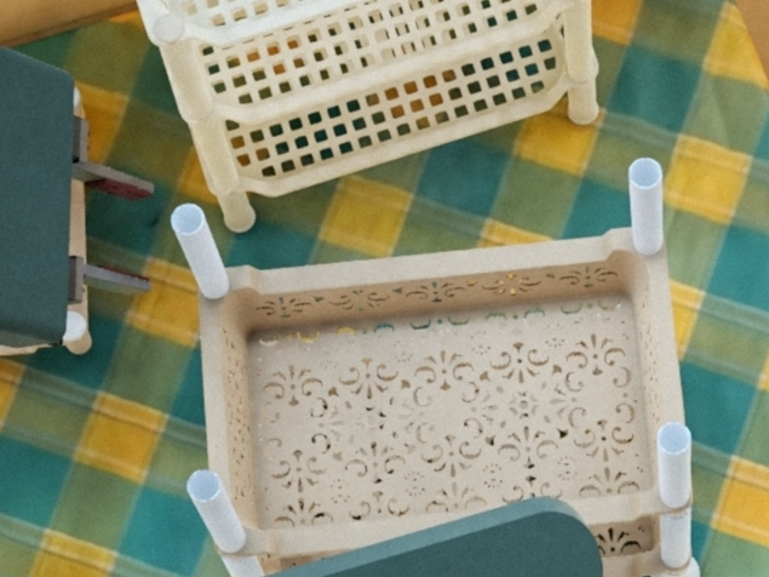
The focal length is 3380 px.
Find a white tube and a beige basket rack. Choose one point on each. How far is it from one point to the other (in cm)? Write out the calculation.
White tube: at (222, 524), depth ≈ 185.7 cm
Beige basket rack: at (248, 462), depth ≈ 197.0 cm
Difference across the image ≈ 3.2 cm
Depth difference = 197.0 - 185.7 = 11.3 cm
Straight-line distance = √(difference across the image² + depth difference²) = √(3.2² + 11.3²) = 11.7 cm
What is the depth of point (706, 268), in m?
2.155
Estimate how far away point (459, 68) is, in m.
2.159
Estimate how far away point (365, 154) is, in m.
2.134
